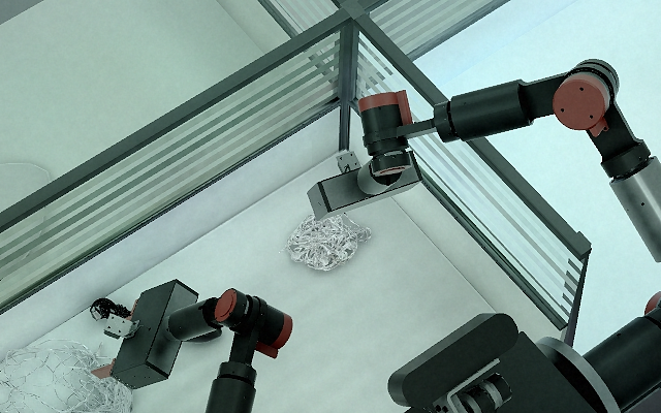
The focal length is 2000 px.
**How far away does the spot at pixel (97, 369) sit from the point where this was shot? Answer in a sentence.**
That's 2.9 m.

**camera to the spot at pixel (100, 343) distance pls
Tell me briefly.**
About 3.0 m from the camera.

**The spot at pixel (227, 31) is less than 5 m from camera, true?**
Yes.

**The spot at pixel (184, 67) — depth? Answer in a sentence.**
Its depth is about 3.2 m.

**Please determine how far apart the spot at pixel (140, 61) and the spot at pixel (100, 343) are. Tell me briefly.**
About 0.5 m, straight-line.

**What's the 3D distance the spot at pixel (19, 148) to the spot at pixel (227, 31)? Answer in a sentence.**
It's about 0.4 m.

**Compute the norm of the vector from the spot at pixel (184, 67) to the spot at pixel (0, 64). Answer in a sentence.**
I'd say 0.3 m.

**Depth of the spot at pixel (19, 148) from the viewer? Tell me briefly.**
Looks like 3.1 m.

